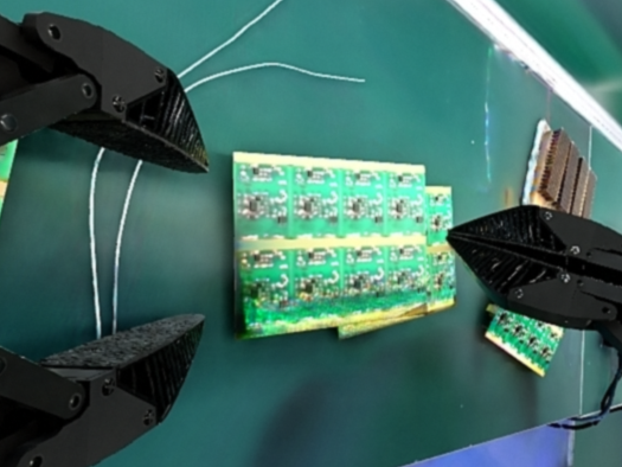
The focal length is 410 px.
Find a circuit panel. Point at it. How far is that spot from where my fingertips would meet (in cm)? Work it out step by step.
Where the fingertips would meet: at (203, 243), depth ≈ 19.6 cm
Circuit panel: at (331, 267), depth ≈ 24.1 cm
Ahead = object depth − fingertip depth = 24.1 − 19.6 = 4.5 cm
Right of the fingertips ≈ 5.6 cm
Down from the fingertips ≈ 1.6 cm
Distance = √(ahead² + right² + down²) = √(4.5² + 5.6² + 1.6²) = 7.4 cm
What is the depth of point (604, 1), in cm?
63.4
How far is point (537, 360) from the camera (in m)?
0.43
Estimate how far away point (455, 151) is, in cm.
36.8
